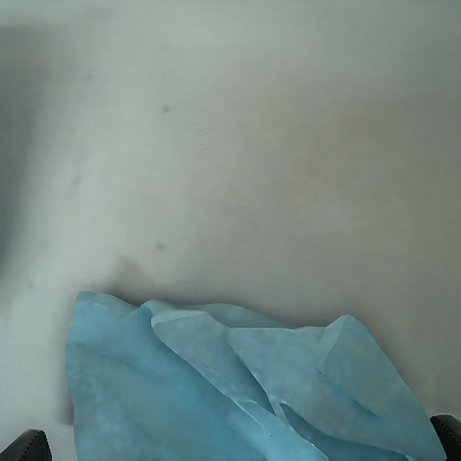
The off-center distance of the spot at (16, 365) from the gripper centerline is 6 centimeters left.
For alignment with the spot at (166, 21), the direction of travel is left.
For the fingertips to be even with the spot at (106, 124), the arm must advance 4 centimeters.
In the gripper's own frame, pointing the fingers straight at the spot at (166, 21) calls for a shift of 2 centimeters left and 9 centimeters up.
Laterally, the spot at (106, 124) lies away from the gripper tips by 3 centimeters left.
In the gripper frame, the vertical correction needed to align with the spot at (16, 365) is 1 centimeter up.
